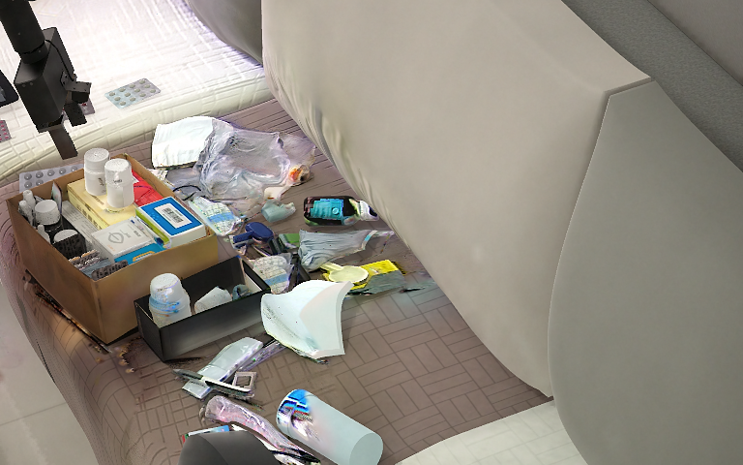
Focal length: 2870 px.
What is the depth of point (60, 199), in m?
4.095
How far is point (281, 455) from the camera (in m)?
3.705
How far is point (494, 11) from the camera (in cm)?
371.6
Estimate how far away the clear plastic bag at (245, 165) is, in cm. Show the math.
Actual size: about 13.4 cm
Edges: (199, 156), (288, 174)
Size in pixels = sqrt((288 - 199)^2 + (174 - 156)^2) = 91 px
Depth = focal length * actual size / size in pixels = 2870 * 13.4 / 91 = 422.6 cm
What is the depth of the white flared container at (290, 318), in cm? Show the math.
Actual size: about 10.9 cm
Edges: (262, 317), (340, 320)
Size in pixels = sqrt((340 - 262)^2 + (320 - 317)^2) = 78 px
Depth = focal length * actual size / size in pixels = 2870 * 10.9 / 78 = 401.1 cm
